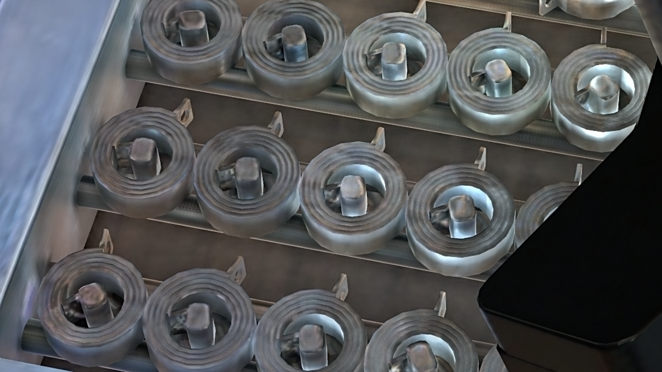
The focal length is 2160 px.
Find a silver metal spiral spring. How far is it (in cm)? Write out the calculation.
Position in the image: (329, 195)
Edge pixels: (302, 220), (406, 177)
Apparent span = √((406 − 302)² + (220 − 177)²) = 113 px
True span ≈ 2.2 cm
Distance from the camera = focal length × true span / apparent span = 2160 × 2.2 / 113 = 42.1 cm
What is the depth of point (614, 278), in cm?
24.0
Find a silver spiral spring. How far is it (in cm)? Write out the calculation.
Position in the image: (90, 296)
Edge pixels: (60, 260), (127, 354)
Apparent span = √((127 − 60)² + (354 − 260)²) = 115 px
True span ≈ 2.3 cm
Distance from the camera = focal length × true span / apparent span = 2160 × 2.3 / 115 = 43.2 cm
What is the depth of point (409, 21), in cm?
45.7
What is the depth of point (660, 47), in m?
0.266
